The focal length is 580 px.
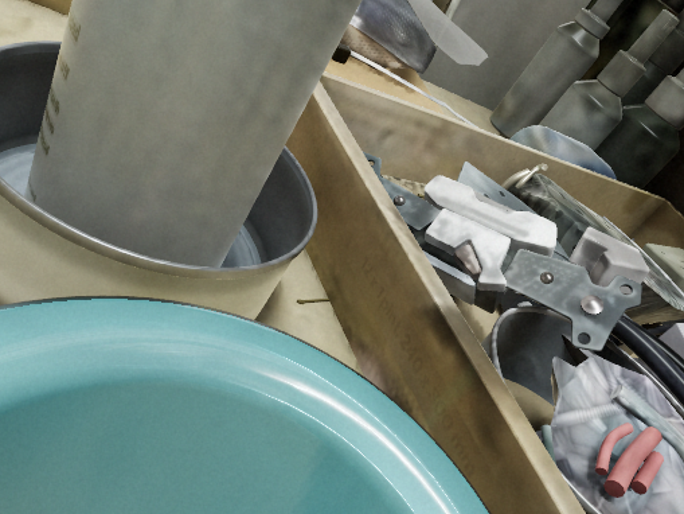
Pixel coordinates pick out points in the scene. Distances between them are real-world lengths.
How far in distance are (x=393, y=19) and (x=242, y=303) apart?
23.5 centimetres

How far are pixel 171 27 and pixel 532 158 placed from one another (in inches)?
9.30

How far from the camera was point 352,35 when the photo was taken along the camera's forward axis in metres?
0.319

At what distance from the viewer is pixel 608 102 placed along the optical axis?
14.71 inches

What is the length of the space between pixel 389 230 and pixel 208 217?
0.052 metres

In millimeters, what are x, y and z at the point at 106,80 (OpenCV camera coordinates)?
(-44, -33, 116)

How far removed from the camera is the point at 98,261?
12.0 cm

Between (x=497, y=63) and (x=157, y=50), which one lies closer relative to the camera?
(x=157, y=50)

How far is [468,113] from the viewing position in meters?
0.443

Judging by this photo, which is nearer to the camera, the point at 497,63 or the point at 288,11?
the point at 288,11

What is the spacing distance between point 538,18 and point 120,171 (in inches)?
21.23

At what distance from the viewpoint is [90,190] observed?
0.422 feet

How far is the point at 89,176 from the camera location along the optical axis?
127 mm

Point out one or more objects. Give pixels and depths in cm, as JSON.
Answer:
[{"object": "squeeze bottle", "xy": [581, 117], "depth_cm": 37.9}]

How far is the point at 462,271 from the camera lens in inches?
7.26

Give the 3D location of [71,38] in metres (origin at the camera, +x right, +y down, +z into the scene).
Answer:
(-0.052, -0.042, 0.120)

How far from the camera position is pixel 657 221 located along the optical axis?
0.392 meters

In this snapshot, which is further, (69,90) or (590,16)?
(590,16)
